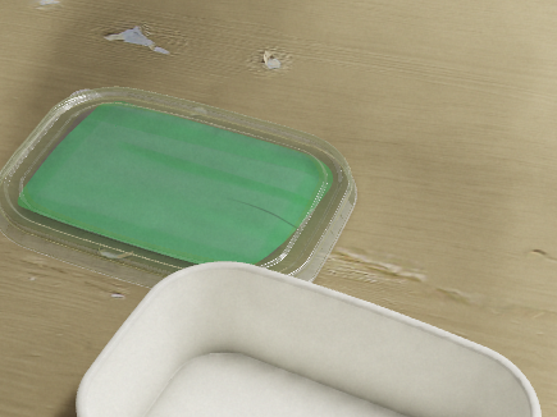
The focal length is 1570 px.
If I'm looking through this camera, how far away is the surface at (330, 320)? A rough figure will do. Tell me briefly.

26 inches or so.

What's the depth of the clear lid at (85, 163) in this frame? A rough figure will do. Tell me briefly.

Looks like 30 inches.

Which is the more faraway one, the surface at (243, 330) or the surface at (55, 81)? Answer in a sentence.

I think the surface at (55, 81).

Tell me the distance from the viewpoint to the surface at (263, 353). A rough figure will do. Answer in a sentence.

That's 27 inches.

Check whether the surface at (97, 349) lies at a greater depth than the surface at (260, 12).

no

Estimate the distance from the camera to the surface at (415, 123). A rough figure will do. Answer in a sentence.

The camera is 32 inches from the surface at (415, 123).

